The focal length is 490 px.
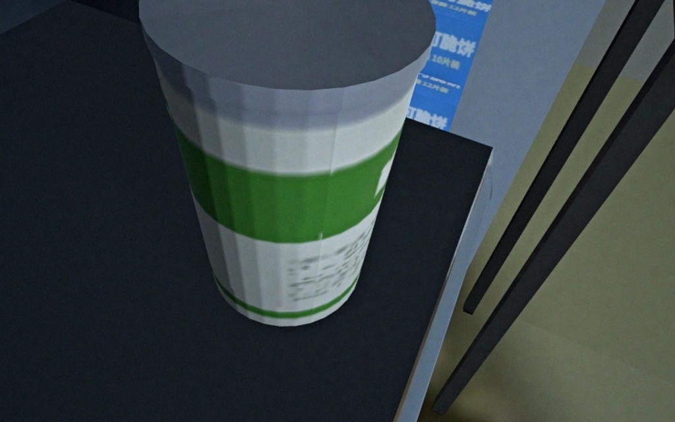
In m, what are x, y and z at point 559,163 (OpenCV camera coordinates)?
(0.586, -0.124, 1.284)

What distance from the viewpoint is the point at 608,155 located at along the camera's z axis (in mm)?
759

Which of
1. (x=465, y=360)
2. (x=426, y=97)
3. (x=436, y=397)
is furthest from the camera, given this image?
(x=436, y=397)

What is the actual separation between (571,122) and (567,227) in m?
0.425

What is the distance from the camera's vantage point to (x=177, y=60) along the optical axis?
3.47 inches

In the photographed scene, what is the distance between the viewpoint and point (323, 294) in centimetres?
15.1

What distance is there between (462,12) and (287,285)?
0.301m

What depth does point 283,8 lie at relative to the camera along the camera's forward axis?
0.103m

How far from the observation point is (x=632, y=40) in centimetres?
101.7

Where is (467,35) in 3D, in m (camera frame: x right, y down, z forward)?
(0.096, -0.130, 0.362)

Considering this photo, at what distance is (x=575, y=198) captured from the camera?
2.750 ft

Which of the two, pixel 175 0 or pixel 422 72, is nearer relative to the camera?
pixel 175 0

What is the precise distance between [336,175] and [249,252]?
37mm

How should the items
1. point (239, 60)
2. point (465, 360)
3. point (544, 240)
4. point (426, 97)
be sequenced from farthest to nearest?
point (465, 360) > point (544, 240) > point (426, 97) > point (239, 60)

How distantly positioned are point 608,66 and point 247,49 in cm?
119.0

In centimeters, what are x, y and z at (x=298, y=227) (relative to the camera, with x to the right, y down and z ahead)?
(-0.9, 0.4, 11.9)

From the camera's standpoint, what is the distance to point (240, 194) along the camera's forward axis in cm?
11.1

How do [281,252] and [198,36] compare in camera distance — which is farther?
[281,252]

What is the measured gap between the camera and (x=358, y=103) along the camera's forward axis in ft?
0.300

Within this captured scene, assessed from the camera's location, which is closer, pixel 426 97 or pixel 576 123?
pixel 426 97

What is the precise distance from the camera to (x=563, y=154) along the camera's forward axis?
126.2 cm
